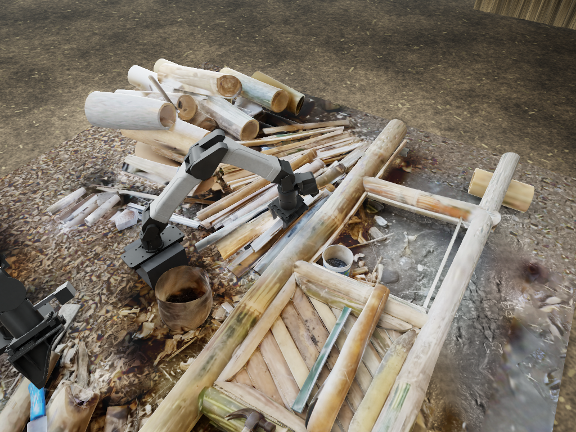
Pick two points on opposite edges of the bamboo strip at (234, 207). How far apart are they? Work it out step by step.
True size ~ 26.6 cm
Endpoints: (202, 226), (265, 191)
Size in pixels = sqrt((265 - 202)**2 + (226 - 191)**2) = 72 px
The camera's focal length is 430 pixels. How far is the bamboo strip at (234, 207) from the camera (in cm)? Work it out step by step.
Distance = focal length * true size / size in pixels = 430 * 26.6 / 72 = 158.9 cm
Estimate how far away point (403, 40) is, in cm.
283.7
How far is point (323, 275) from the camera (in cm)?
130.3
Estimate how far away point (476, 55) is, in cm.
268.1
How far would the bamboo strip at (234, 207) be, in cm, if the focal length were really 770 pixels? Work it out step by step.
Distance = focal length * true size / size in pixels = 770 * 26.6 / 72 = 284.5 cm
